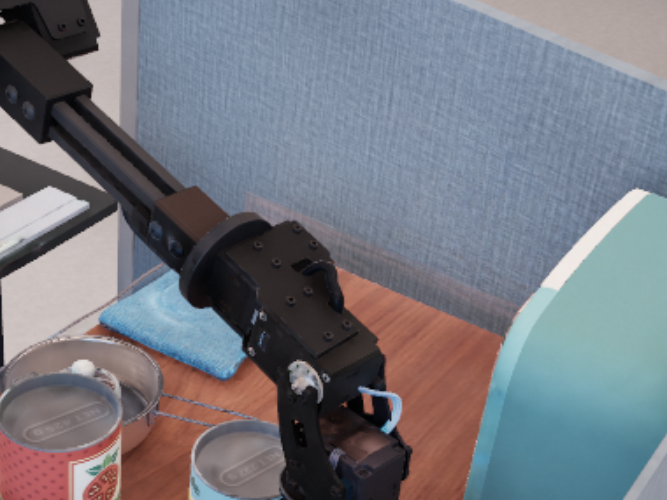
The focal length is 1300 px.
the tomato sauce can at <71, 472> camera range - 0.657 m
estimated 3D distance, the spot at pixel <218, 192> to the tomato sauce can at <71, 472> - 0.555 m
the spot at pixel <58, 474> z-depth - 0.655 m
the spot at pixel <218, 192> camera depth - 1.186 m
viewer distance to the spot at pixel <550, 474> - 0.666 m
